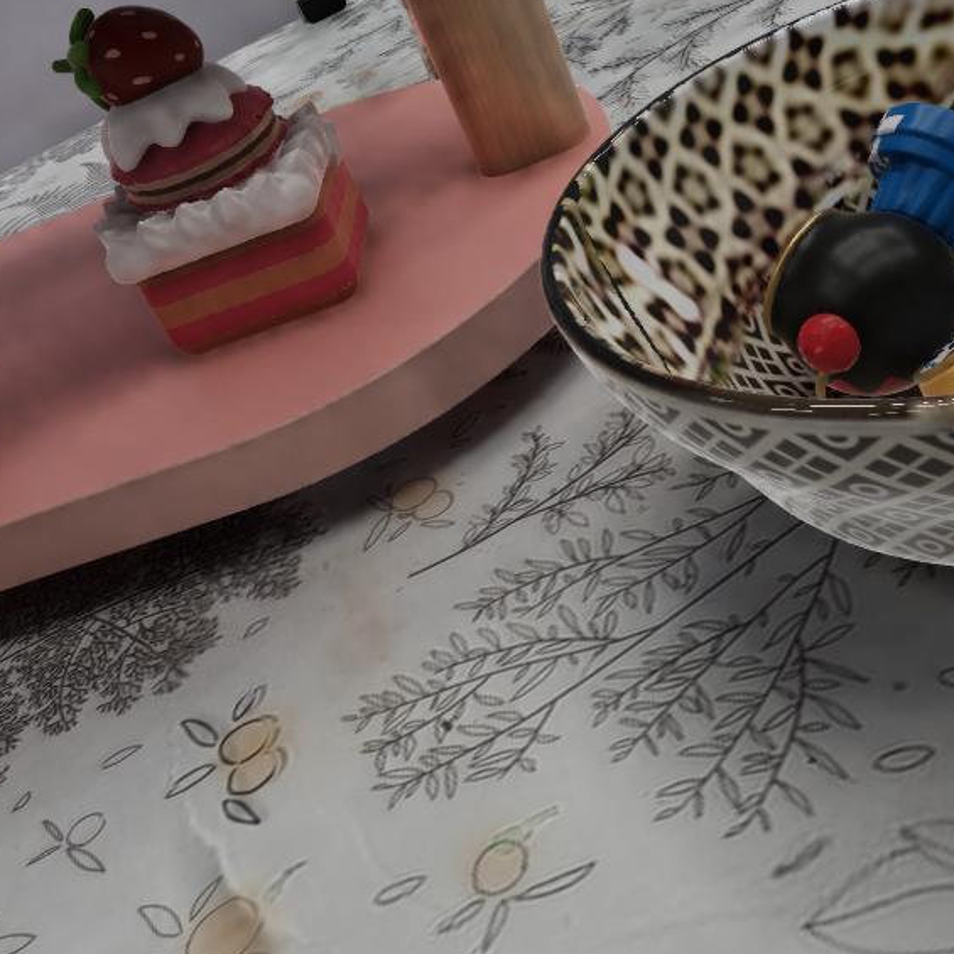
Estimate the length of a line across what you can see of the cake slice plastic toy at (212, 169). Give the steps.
Physical size ≈ 7.1 cm
Opposite edges: (154, 8), (269, 328)
Size in the image = √((269 - 154)² + (328 - 8)²) = 340 px
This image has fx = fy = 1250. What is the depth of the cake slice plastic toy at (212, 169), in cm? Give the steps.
Depth = focal length · physical size / size in the image = 1250 · 7.1 / 340 = 26.1 cm
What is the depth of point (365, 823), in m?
0.191
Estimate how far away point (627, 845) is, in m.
0.171
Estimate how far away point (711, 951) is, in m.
0.154
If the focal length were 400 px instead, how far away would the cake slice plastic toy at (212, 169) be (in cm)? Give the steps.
Depth = focal length · physical size / size in the image = 400 · 7.1 / 340 = 8.4 cm
